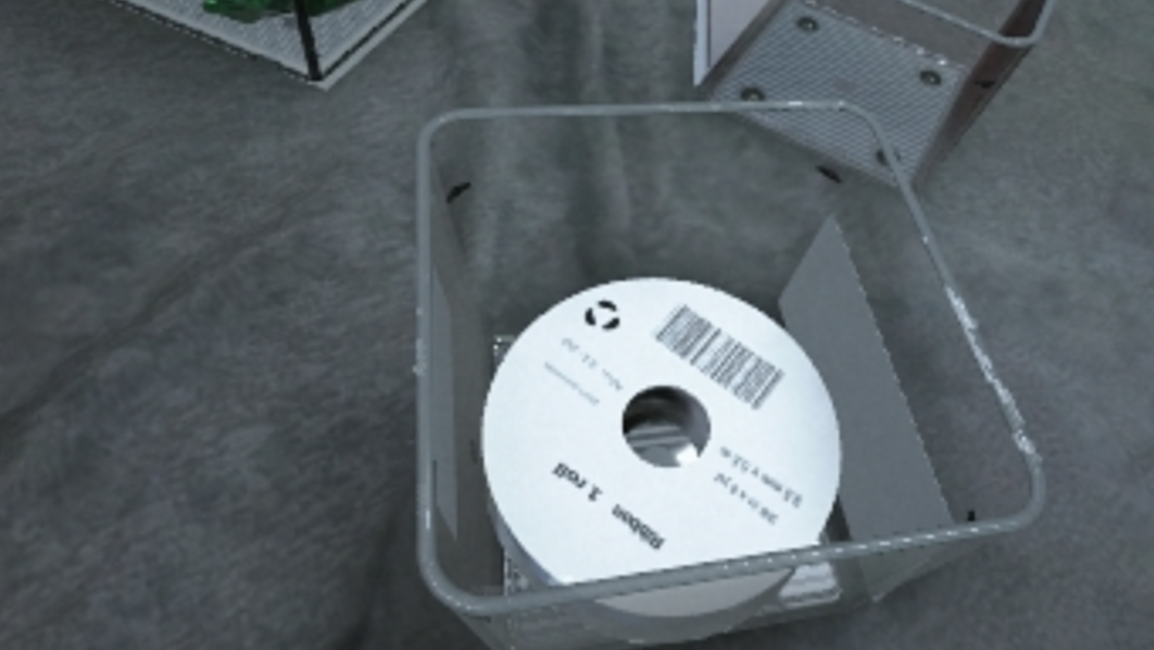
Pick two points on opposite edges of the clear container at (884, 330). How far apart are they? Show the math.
Physical span ≈ 10.2 cm
Opposite edges: (416, 389), (997, 373)
Apparent span = √((997 − 416)² + (389 − 373)²) = 581 px
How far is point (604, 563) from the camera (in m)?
0.179
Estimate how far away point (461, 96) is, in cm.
28.9
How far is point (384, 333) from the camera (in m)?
0.235
